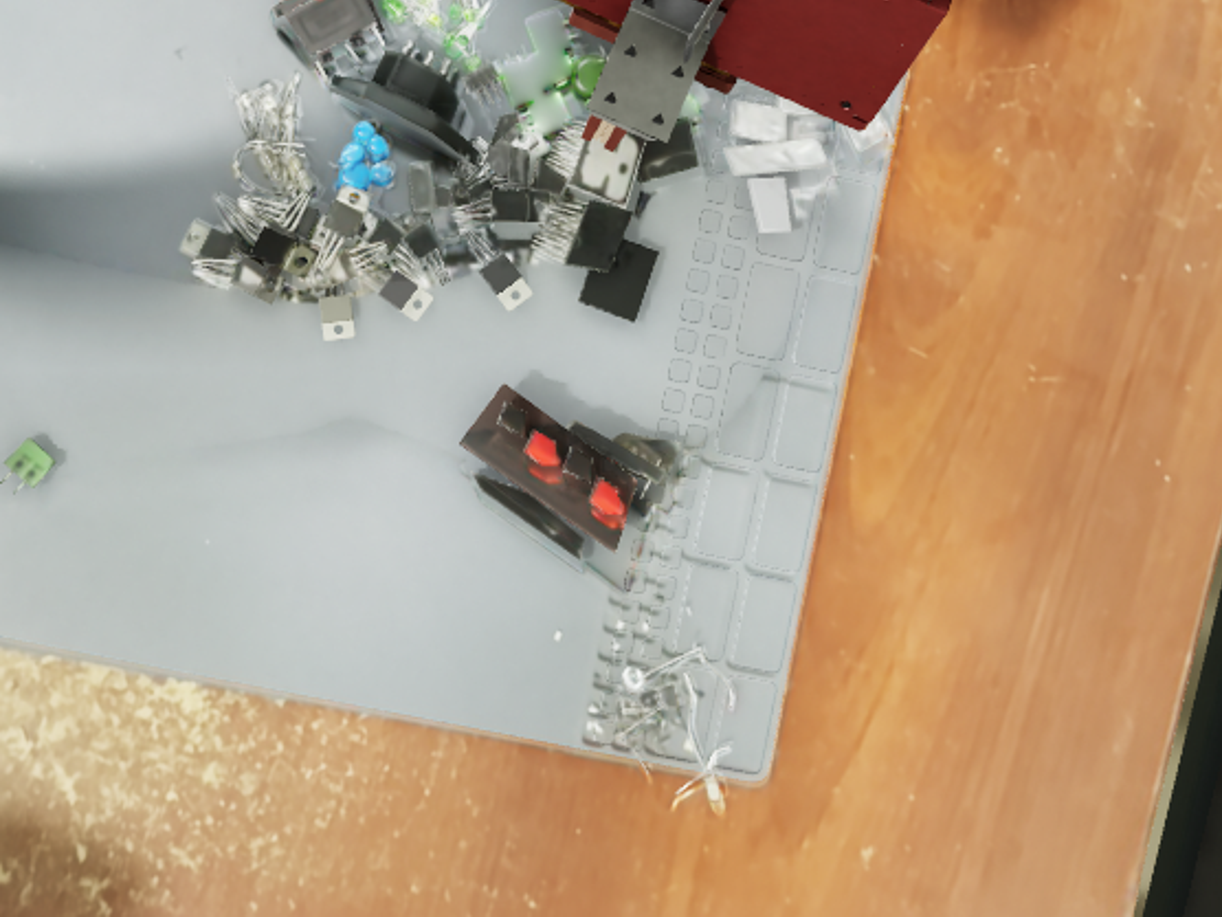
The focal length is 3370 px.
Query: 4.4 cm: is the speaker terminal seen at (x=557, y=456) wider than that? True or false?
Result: false
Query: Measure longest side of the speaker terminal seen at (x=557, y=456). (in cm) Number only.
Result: 5.9
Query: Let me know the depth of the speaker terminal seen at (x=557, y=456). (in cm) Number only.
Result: 112.2
